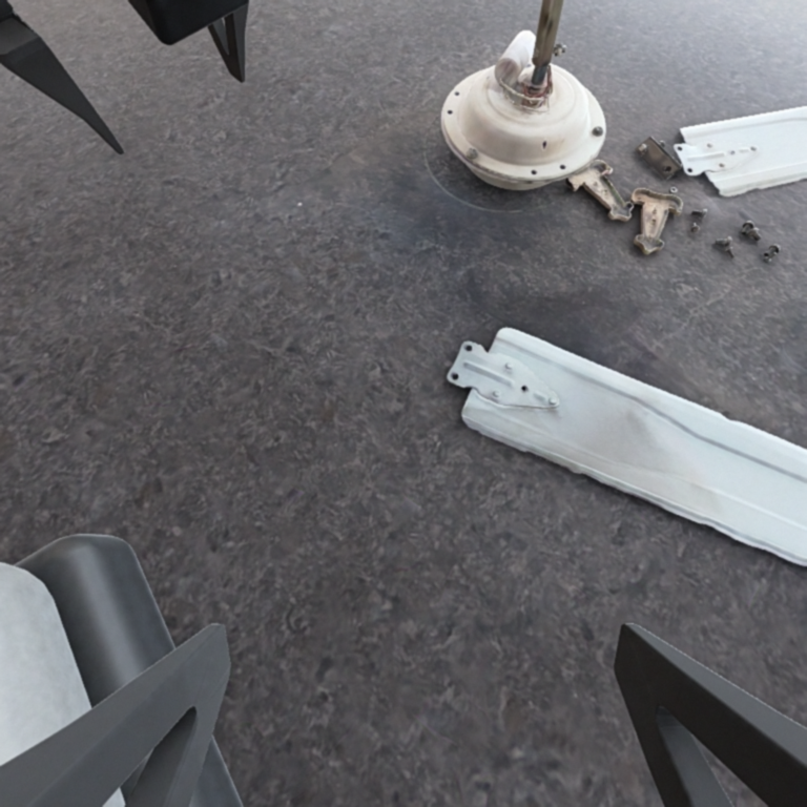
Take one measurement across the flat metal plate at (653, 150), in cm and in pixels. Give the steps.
Real size ≈ 5.9 cm
Edge pixels: (644, 140), (676, 172)
Size in the image = √((676 - 644)² + (172 - 140)²) = 45 px
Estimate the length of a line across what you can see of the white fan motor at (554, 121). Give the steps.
Real size ≈ 14.7 cm
Edge pixels: (495, 63), (593, 160)
Size in the image = √((593 - 495)² + (160 - 63)²) = 138 px
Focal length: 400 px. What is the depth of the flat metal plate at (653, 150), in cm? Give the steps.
Depth = focal length · real size / size in the image = 400 · 5.9 / 45 = 52.4 cm
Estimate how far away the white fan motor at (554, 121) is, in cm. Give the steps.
Depth = focal length · real size / size in the image = 400 · 14.7 / 138 = 42.6 cm
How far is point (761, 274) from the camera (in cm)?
45.9
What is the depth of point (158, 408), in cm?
41.0
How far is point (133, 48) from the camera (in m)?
0.600
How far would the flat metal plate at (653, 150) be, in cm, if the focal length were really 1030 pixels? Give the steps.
Depth = focal length · real size / size in the image = 1030 · 5.9 / 45 = 135.0 cm
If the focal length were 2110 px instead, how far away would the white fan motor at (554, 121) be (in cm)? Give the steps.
Depth = focal length · real size / size in the image = 2110 · 14.7 / 138 = 224.8 cm
